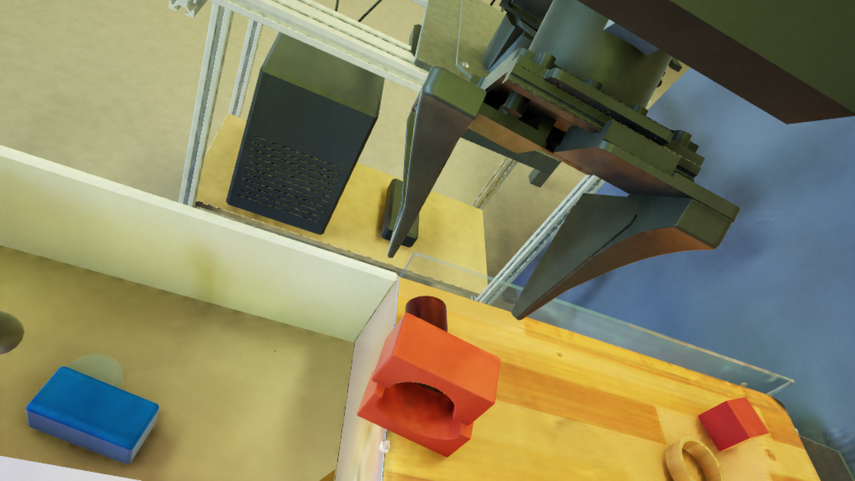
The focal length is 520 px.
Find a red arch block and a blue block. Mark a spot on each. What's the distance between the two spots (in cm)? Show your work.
Red arch block: at (453, 372), depth ≈ 27.0 cm
Blue block: at (92, 420), depth ≈ 29.4 cm
Offset across the image ≈ 20.5 cm
Depth offset = 29.4 - 27.0 = 2.4 cm
Distance = sqrt(offset across the image^2 + depth offset^2) = sqrt(20.5^2 + 2.4^2) = 20.6 cm
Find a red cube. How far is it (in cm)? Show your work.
Pixel: (733, 432)
Edge pixels: (709, 435), (756, 412)
Apparent size = sqrt((756 - 709)^2 + (435 - 412)^2) = 52 px
Actual size ≈ 4.0 cm
Depth = focal length * actual size / apparent size = 520 * 4.0 / 52 = 40.0 cm
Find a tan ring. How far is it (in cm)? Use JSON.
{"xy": [707, 455], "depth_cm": 38.5}
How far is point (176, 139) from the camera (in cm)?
109.9
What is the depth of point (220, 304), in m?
0.404
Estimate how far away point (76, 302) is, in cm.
35.9
